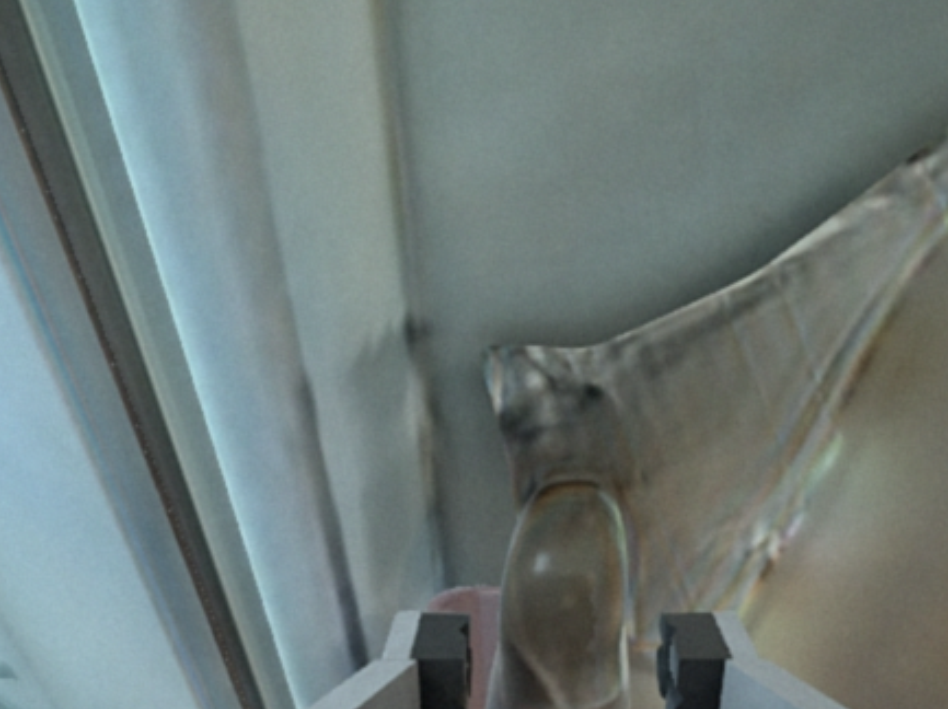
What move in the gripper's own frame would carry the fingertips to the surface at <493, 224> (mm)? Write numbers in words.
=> fifteen millimetres left, seventy-nine millimetres up, forty-nine millimetres forward
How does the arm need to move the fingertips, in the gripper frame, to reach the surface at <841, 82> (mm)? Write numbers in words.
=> fifty-seven millimetres right, one hundred seven millimetres up, thirty-nine millimetres forward
